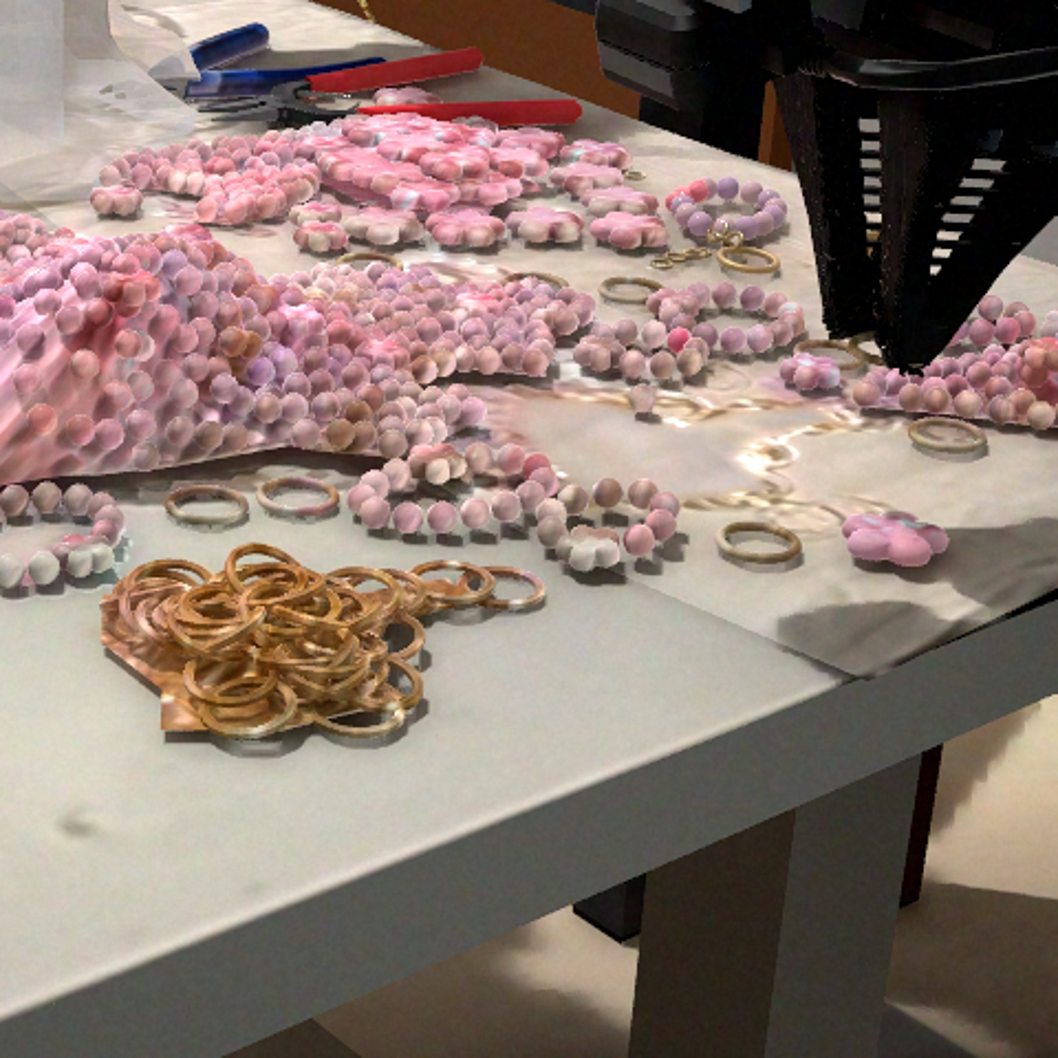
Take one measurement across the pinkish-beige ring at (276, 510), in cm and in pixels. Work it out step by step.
Real span ≈ 2.3 cm
Edges: (255, 497), (338, 497)
Span in pixels = 338 − 255 = 83 px
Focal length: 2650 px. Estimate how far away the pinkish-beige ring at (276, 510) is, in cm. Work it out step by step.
Depth = focal length × real span / span in pixels = 2650 × 2.3 / 83 = 73.4 cm
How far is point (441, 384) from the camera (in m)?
0.80
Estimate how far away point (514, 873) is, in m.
0.58
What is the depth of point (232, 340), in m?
0.76
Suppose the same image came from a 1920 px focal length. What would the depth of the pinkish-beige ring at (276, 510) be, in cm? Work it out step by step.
Depth = focal length × real span / span in pixels = 1920 × 2.3 / 83 = 53.2 cm
